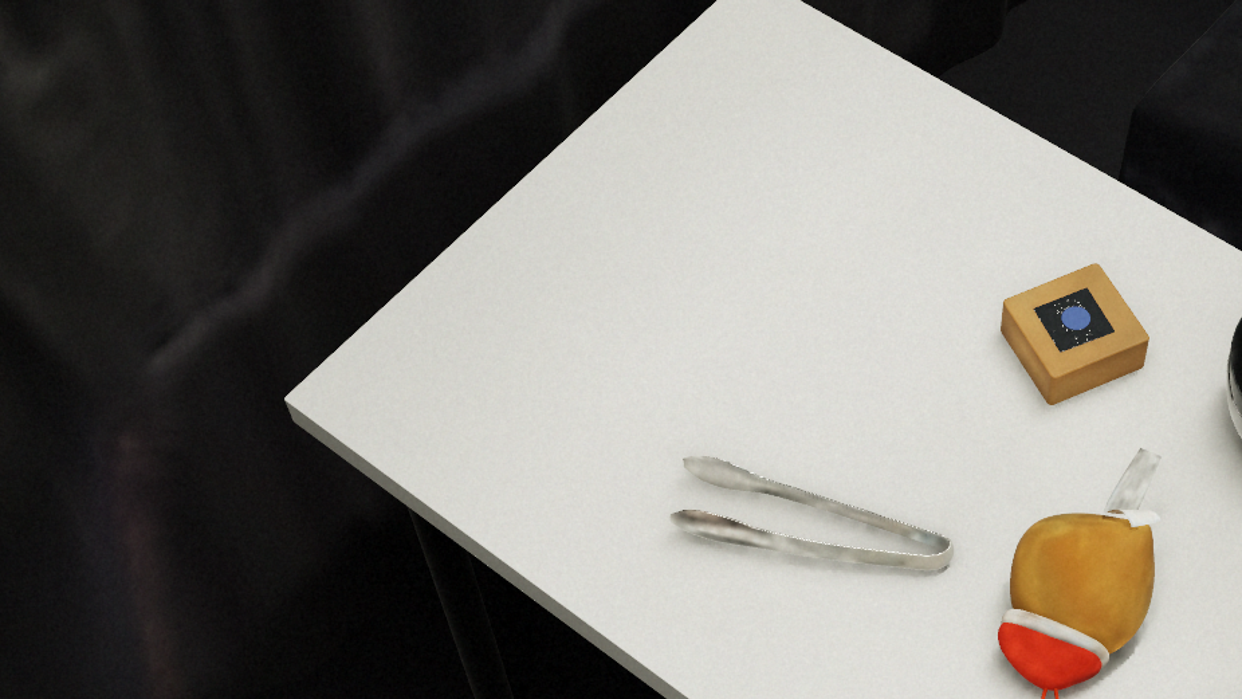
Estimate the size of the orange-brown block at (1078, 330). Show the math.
Real size: about 9.8 cm
Edge pixels: (1018, 356), (1131, 309)
Size in the image = sqrt((1131 - 1018)^2 + (356 - 309)^2) = 122 px
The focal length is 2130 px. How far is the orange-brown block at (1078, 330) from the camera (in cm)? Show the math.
Distance from the camera = focal length * real size / size in the image = 2130 * 9.8 / 122 = 171.1 cm
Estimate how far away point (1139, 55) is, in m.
2.88
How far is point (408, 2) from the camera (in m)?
1.96
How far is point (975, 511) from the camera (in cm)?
168.1
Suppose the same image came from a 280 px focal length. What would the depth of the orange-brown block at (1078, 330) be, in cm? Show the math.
Distance from the camera = focal length * real size / size in the image = 280 * 9.8 / 122 = 22.5 cm
